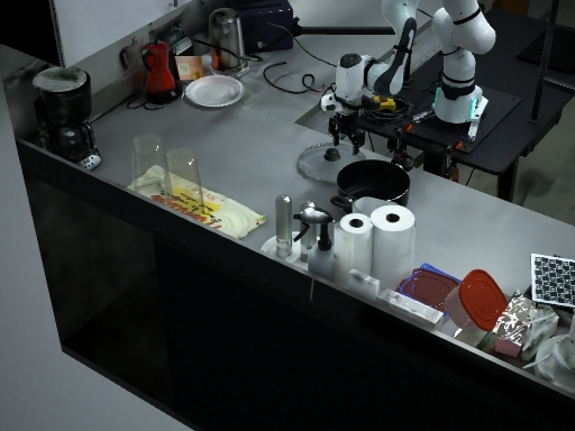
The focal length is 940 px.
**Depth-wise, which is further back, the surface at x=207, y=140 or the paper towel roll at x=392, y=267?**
the surface at x=207, y=140

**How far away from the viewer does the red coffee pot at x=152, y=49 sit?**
3.59m

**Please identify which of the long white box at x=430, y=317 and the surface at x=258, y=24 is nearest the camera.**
the long white box at x=430, y=317

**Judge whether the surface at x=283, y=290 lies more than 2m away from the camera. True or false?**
true

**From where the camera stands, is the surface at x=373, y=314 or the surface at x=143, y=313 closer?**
the surface at x=373, y=314

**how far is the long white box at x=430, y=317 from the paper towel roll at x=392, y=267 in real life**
0.20m

